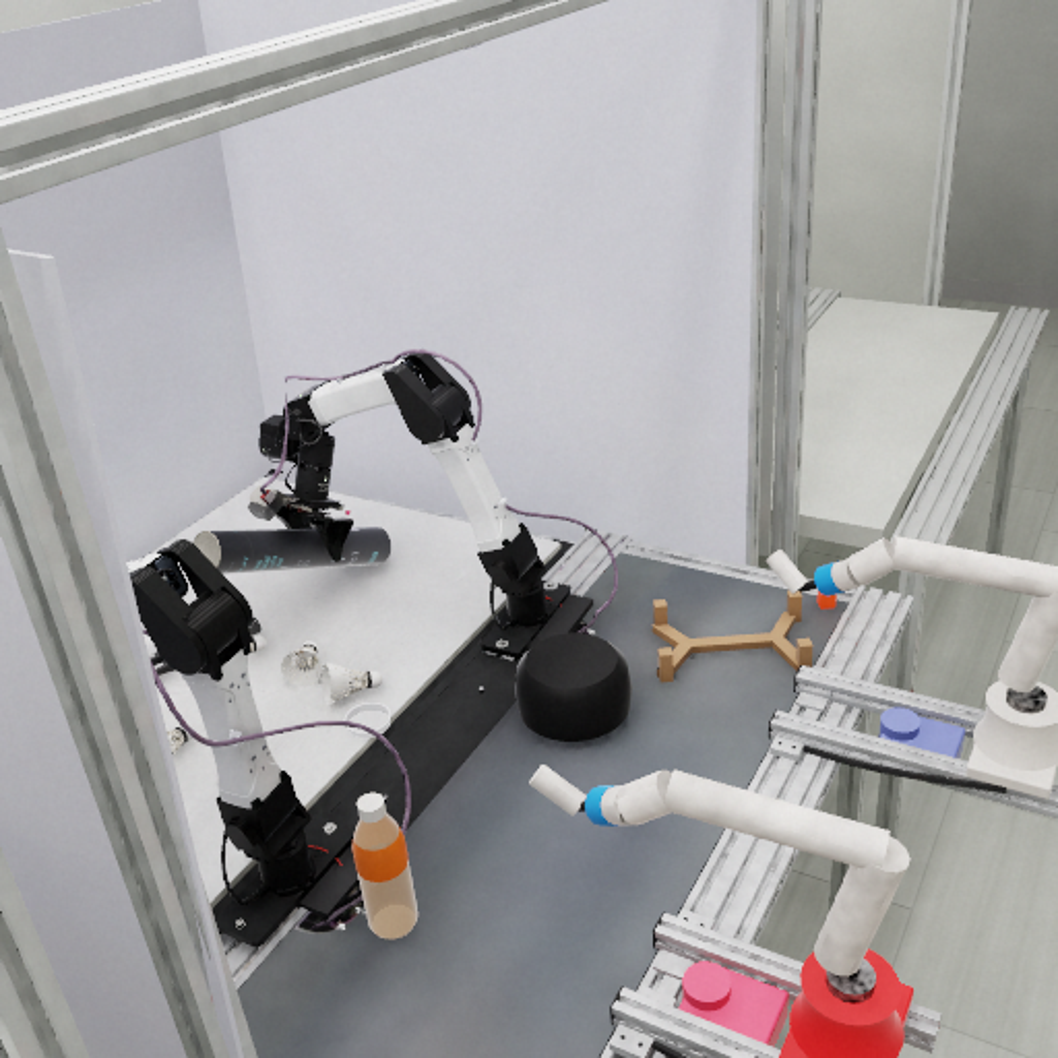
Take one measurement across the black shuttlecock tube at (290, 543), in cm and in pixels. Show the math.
Real size ≈ 6.7 cm
Edges: (290, 529), (292, 569)
Apparent size = √((292 - 290)² + (569 - 529)²) = 40 px
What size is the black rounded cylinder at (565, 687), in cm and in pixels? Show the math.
Real size ≈ 16.6 cm
Edges: (515, 687), (631, 687)
Apparent size = 631 - 515 = 116 px
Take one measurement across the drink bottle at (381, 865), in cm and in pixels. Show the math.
Real size ≈ 5.9 cm
Edges: (357, 870), (409, 860)
Apparent size = √((409 - 357)² + (870 - 860)²) = 53 px
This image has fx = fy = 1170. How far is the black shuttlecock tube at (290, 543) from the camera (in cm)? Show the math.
Distance = focal length · real size / apparent size = 1170 · 6.7 / 40 = 196.0 cm
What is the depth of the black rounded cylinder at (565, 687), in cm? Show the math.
Distance = focal length · real size / apparent size = 1170 · 16.6 / 116 = 167.4 cm
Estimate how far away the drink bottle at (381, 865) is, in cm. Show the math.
Distance = focal length · real size / apparent size = 1170 · 5.9 / 53 = 130.2 cm
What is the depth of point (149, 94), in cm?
72.0
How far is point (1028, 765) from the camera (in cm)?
147.4
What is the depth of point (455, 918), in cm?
140.7
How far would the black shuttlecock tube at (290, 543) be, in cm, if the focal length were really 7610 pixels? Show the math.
Distance = focal length · real size / apparent size = 7610 · 6.7 / 40 = 1274.7 cm
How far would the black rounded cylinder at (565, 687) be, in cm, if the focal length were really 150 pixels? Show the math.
Distance = focal length · real size / apparent size = 150 · 16.6 / 116 = 21.5 cm
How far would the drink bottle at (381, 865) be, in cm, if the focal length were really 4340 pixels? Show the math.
Distance = focal length · real size / apparent size = 4340 · 5.9 / 53 = 483.1 cm
